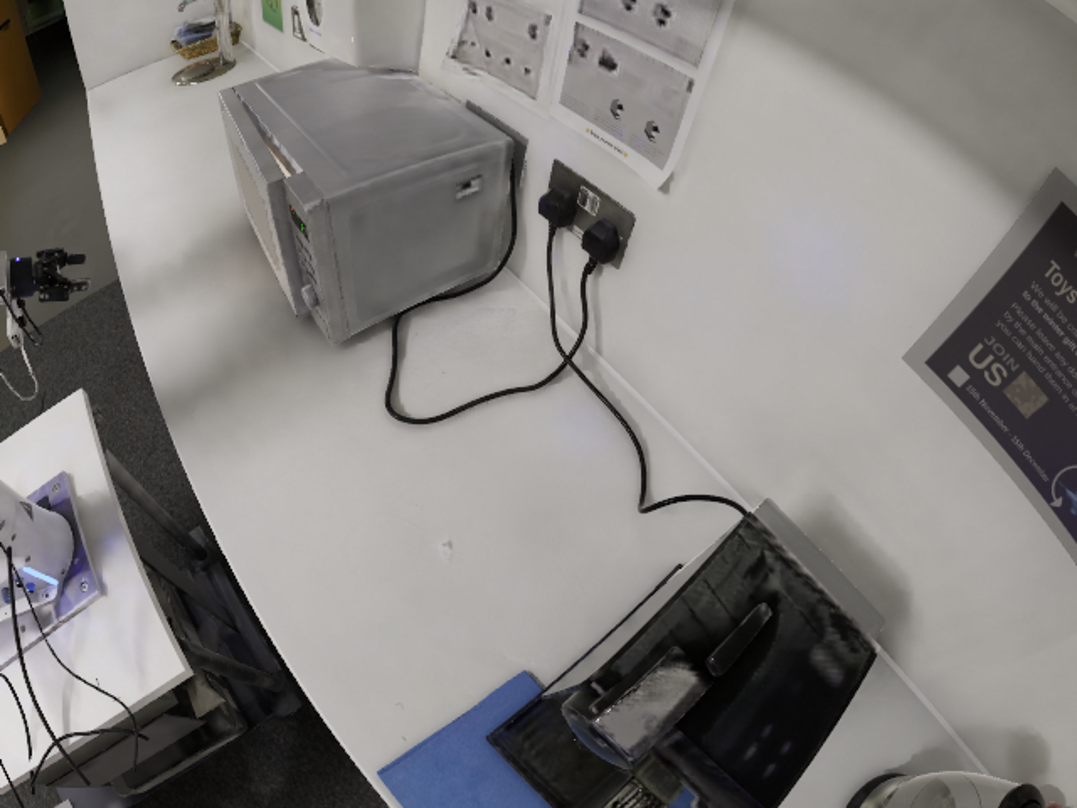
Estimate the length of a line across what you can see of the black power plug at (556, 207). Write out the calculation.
Actual size ≈ 5.3 cm
Edge pixels: (549, 190), (566, 227)
Size in pixels = sqrt((566 - 549)^2 + (227 - 190)^2) = 41 px
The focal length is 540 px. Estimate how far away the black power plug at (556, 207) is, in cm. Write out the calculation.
Depth = focal length * actual size / size in pixels = 540 * 5.3 / 41 = 69.8 cm
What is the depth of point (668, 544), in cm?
64.8
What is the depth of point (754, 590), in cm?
37.8
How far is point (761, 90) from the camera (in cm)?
40.0
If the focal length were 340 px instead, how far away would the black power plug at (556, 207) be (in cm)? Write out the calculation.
Depth = focal length * actual size / size in pixels = 340 * 5.3 / 41 = 44.0 cm
